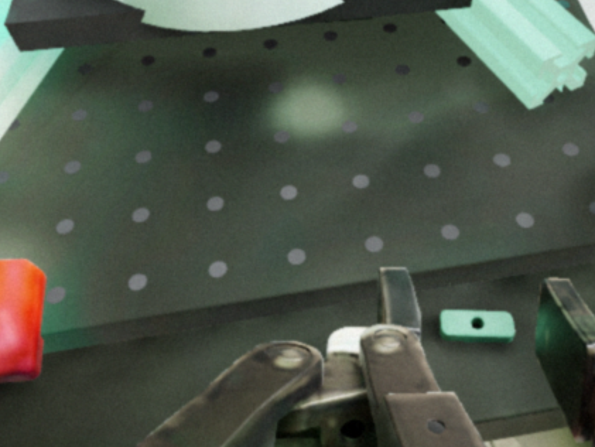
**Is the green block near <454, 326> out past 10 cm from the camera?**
yes

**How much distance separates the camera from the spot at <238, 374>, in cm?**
11.5 cm

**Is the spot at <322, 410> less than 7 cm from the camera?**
no

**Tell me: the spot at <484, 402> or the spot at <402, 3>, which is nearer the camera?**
the spot at <484, 402>

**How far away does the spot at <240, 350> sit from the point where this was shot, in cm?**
21.0 cm

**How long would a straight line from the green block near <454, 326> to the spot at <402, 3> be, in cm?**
11.9 cm

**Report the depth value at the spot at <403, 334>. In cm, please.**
12.7 cm

